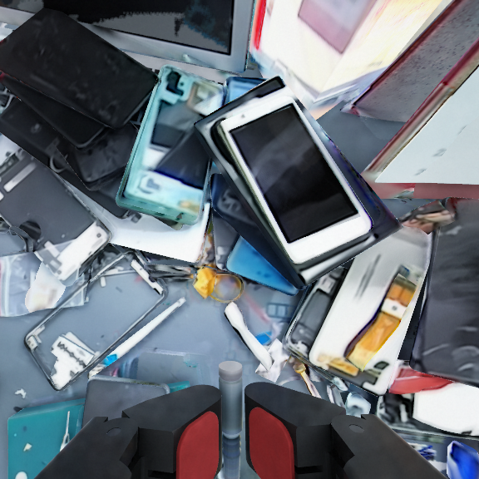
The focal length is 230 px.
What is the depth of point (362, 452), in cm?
9.3
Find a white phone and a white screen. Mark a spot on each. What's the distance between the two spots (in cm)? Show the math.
White phone: pixel (311, 185), depth ≈ 20.3 cm
White screen: pixel (362, 316), depth ≈ 21.8 cm
Offset in the image plane ≈ 13.3 cm
Depth offset = 21.8 - 20.3 = 1.5 cm
Total distance = √(offset in the image plane² + depth offset²) = √(13.3² + 1.5²) = 13.4 cm
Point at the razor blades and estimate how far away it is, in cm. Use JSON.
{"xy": [66, 368], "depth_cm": 22.7}
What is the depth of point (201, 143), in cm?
23.8
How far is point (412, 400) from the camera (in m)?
0.208
